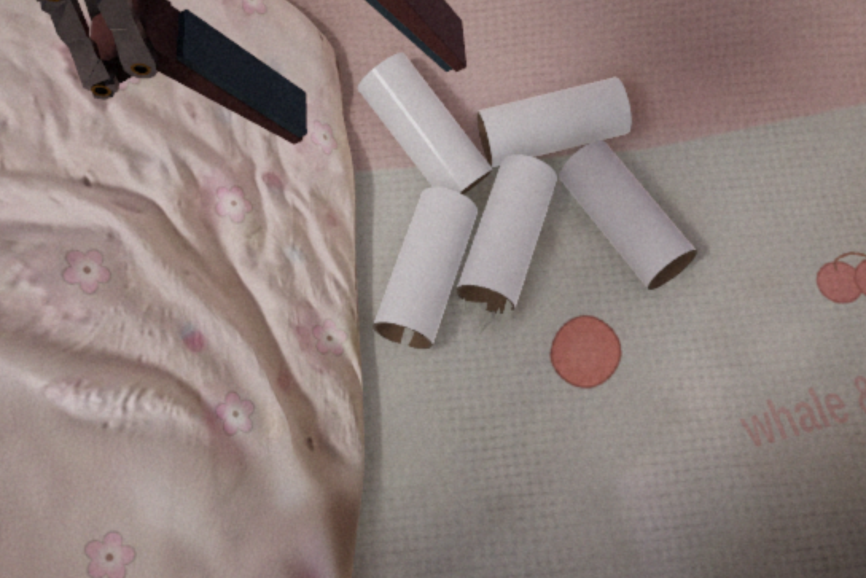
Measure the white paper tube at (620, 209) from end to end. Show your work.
Actual size ≈ 10.9 cm
Edge pixels: (574, 153), (676, 275)
Size in pixels = sqrt((676 - 574)^2 + (275 - 153)^2) = 159 px
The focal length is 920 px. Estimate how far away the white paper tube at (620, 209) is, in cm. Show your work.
Depth = focal length * actual size / size in pixels = 920 * 10.9 / 159 = 63.1 cm
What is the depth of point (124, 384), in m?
0.482
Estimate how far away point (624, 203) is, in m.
0.612
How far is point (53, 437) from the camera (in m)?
0.462
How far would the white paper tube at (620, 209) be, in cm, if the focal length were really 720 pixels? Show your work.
Depth = focal length * actual size / size in pixels = 720 * 10.9 / 159 = 49.4 cm
